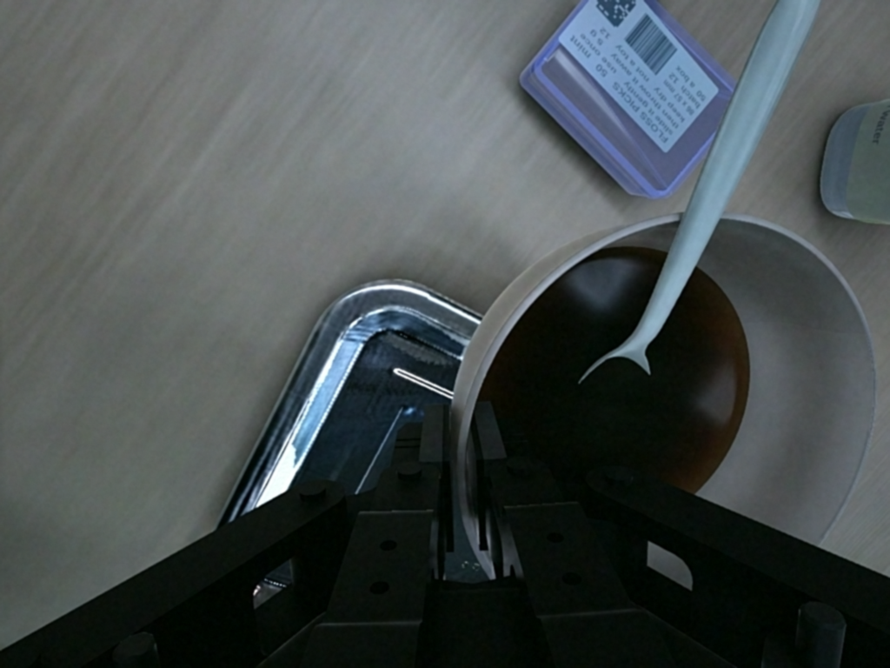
Is the gripper more to the left than the purple plastic box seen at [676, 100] is?
Yes.
What distance separates the purple plastic box from the camera?
229 millimeters.
